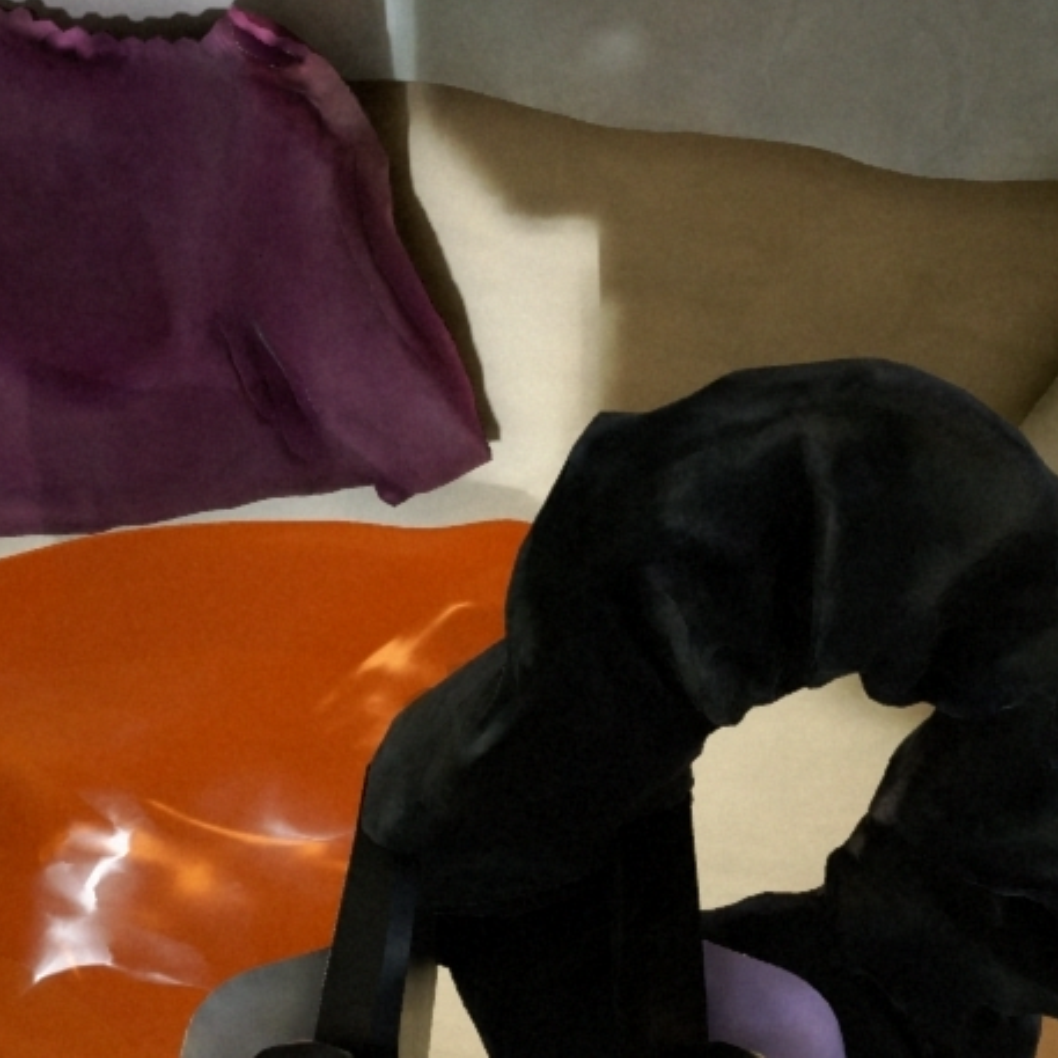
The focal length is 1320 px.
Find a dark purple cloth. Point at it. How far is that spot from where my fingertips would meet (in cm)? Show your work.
Where the fingertips would meet: pixel (531, 823), depth ≈ 14.7 cm
Dark purple cloth: pixel (91, 359), depth ≈ 21.0 cm
Ahead = object depth - fingertip depth = 21.0 - 14.7 = 6.3 cm
Right of the fingertips ≈ -7.3 cm
Down from the fingertips ≈ -5.8 cm
Distance = √(ahead² + right² + down²) = √(6.3² + (-7.3)² + (-5.8)²) = 11.3 cm
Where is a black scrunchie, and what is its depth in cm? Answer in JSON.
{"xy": [841, 556], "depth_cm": 11.4}
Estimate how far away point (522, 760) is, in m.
0.119
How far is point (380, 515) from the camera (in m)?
0.240
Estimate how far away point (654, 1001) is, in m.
0.113
